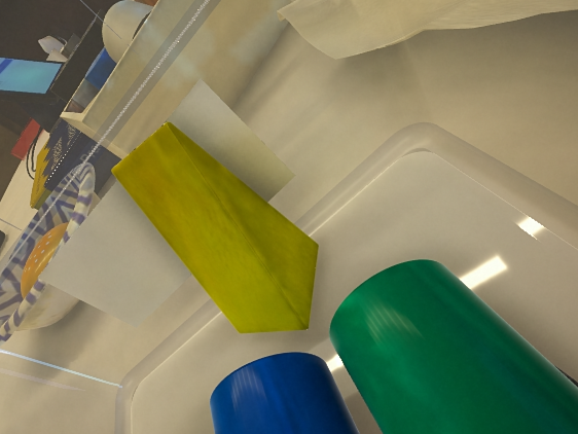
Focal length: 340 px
the yellow toy at (x=242, y=264) aperture needed (m):
0.032
length (the yellow toy at (x=242, y=264)) (m):
0.064
